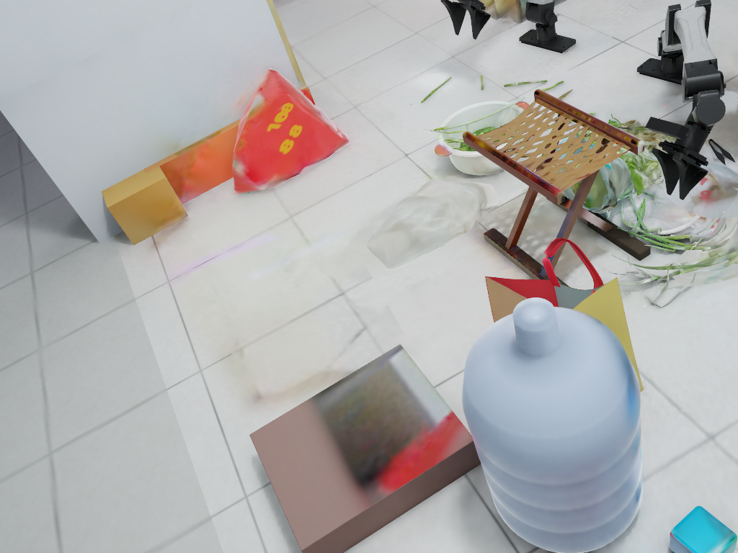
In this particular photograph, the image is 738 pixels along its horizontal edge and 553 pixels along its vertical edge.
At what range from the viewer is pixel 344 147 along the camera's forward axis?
226.2cm

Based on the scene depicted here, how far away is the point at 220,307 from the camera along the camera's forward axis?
1874 millimetres

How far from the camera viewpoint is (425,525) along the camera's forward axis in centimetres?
127.9

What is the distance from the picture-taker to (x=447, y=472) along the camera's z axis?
4.248ft

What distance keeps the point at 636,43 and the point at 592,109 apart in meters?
0.366

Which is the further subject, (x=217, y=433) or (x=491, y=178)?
(x=491, y=178)

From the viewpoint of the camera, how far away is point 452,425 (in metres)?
1.310

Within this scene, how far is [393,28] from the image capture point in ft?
9.102

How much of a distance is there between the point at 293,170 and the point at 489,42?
34.72 inches

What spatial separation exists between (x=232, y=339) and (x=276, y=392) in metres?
0.240

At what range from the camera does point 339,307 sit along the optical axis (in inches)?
68.73

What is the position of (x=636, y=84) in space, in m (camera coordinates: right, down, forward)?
(0.795, -0.572, 2.051)

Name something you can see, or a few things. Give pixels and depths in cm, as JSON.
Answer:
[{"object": "red bag", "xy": [267, 155], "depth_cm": 212.2}, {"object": "translucent plastic bag", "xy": [428, 232], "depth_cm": 178.2}, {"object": "shallow cardboard box", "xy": [391, 428], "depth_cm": 134.4}, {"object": "folding stool", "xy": [543, 165], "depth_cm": 142.4}, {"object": "water jug", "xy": [553, 428], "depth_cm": 92.4}]

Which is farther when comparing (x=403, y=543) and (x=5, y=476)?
(x=5, y=476)

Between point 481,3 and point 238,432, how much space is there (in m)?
1.409

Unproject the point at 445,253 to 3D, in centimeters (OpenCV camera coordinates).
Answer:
(19.6, -5.8, 177.4)

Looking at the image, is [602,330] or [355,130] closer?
[602,330]

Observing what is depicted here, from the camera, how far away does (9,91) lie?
191.0 centimetres
